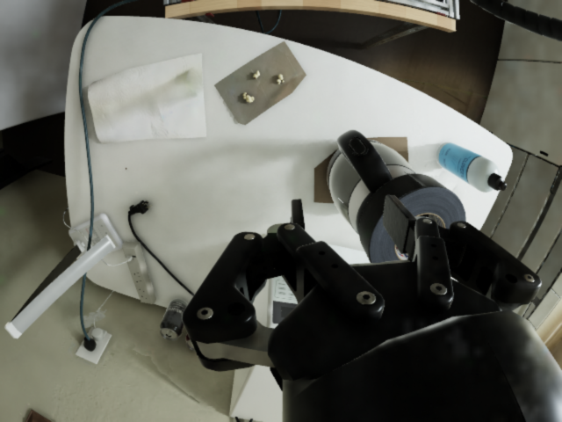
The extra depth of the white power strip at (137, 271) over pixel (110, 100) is 18.6 cm.
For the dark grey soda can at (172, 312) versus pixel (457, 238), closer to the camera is pixel (457, 238).
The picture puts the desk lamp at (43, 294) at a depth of 37.4 cm.
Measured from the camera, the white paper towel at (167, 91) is 48.4 cm away.
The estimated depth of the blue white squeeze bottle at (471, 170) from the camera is 41.3 cm.
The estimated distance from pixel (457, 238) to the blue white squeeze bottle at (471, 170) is 41.4 cm.
